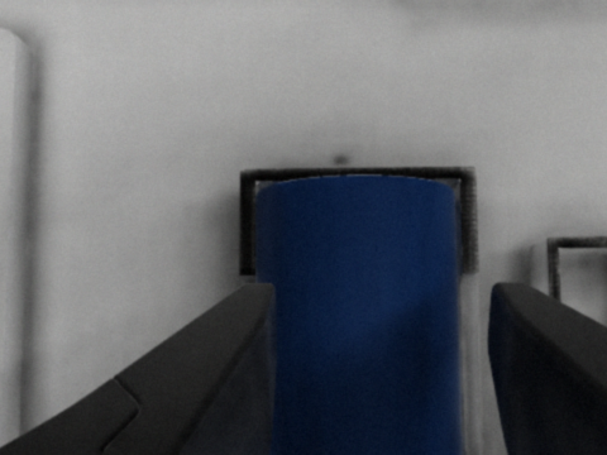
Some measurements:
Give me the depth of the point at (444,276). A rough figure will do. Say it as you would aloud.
five inches
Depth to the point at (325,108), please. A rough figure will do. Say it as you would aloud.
six inches
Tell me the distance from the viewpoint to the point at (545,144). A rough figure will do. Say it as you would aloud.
six inches
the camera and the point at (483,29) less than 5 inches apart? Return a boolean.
false
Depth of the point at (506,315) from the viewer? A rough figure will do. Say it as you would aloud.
four inches
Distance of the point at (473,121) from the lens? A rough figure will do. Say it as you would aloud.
six inches
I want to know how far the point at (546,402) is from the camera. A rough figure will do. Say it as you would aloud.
three inches
